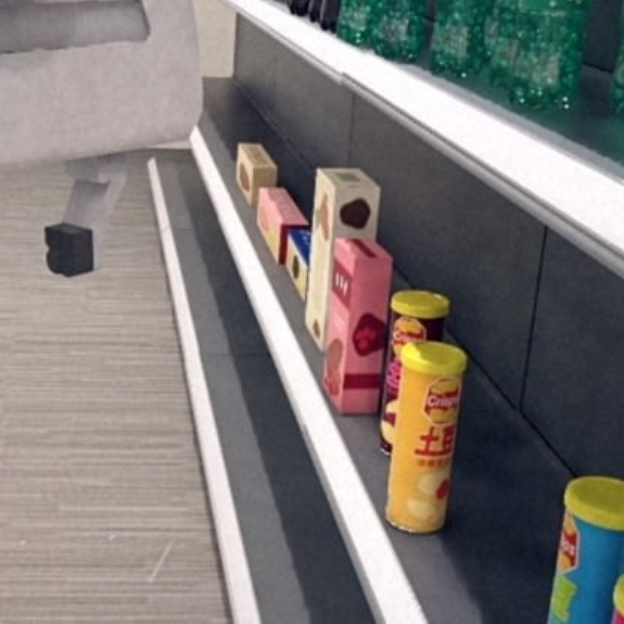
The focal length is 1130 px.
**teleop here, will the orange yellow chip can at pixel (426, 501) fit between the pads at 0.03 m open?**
no

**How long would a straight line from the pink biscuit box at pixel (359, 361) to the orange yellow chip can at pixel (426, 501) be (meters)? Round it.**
0.3 m

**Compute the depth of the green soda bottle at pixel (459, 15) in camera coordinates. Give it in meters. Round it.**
1.3 m

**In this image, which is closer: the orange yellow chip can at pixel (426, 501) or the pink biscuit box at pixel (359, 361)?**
the orange yellow chip can

